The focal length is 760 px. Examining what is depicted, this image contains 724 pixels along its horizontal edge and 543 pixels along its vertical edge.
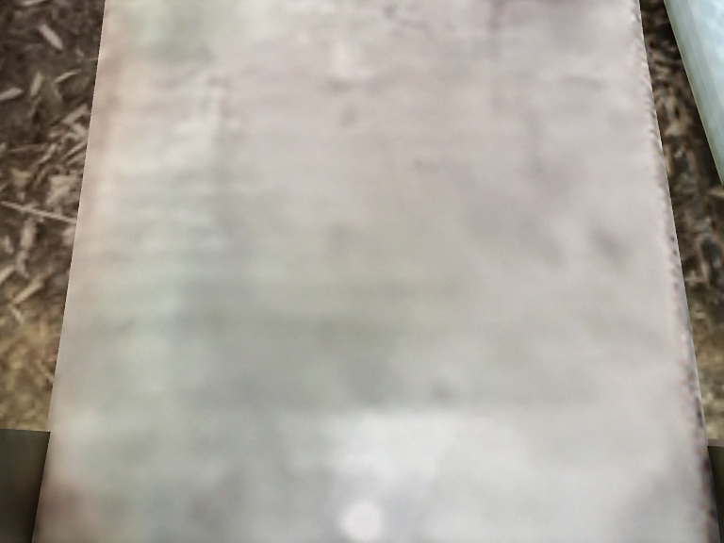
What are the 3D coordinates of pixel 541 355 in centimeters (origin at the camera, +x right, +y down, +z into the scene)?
(1.8, 0.8, 7.5)

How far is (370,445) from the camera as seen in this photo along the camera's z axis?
7.1 centimetres

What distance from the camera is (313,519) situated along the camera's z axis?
0.07m

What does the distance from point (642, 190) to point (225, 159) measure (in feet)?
0.14

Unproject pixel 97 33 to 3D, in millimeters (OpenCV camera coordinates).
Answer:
(-88, -79, 253)

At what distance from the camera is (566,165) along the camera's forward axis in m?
0.08

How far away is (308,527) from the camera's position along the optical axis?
0.226 feet

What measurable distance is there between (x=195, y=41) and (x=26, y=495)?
5.0cm

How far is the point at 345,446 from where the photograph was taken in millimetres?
71

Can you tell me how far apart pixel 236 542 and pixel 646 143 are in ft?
0.19

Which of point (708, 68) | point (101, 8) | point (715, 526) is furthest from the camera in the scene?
point (101, 8)

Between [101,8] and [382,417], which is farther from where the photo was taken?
[101,8]

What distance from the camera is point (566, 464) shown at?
7.1 cm

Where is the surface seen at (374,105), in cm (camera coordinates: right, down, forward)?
(0.1, -1.8, 8.3)

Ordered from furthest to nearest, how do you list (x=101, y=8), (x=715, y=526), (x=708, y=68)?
1. (x=101, y=8)
2. (x=708, y=68)
3. (x=715, y=526)

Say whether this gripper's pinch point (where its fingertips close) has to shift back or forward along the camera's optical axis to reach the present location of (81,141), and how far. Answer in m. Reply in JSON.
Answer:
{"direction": "forward", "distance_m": 0.142}

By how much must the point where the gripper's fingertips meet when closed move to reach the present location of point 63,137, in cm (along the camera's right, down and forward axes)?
(-9.8, -6.6, 14.3)

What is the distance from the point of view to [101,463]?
70 mm

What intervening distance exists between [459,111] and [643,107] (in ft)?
0.07

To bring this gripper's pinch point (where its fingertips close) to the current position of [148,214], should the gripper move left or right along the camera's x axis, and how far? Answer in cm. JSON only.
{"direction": "left", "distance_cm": 2.4}

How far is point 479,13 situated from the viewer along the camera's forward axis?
0.09 m

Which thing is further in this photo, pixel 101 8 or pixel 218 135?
pixel 101 8

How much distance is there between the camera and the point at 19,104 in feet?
0.81

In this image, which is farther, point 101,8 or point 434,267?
point 101,8

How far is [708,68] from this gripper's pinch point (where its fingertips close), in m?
0.17

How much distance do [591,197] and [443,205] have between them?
0.02 meters
